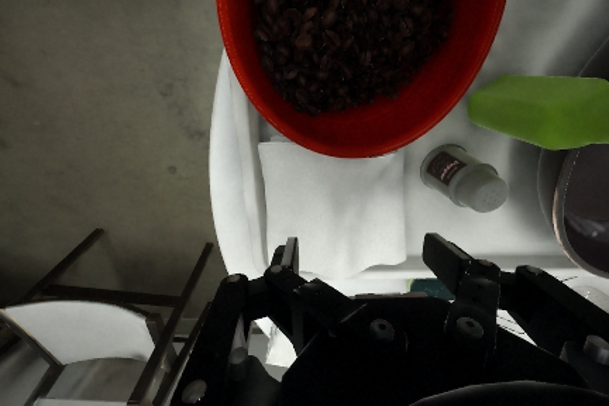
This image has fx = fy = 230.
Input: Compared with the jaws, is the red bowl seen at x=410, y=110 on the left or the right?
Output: right
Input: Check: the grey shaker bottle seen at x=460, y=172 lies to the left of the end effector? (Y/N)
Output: N
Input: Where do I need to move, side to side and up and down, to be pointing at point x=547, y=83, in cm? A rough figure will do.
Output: right 13 centimeters, then up 11 centimeters
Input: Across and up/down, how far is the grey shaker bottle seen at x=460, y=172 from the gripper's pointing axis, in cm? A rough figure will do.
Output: right 9 centimeters, then up 4 centimeters
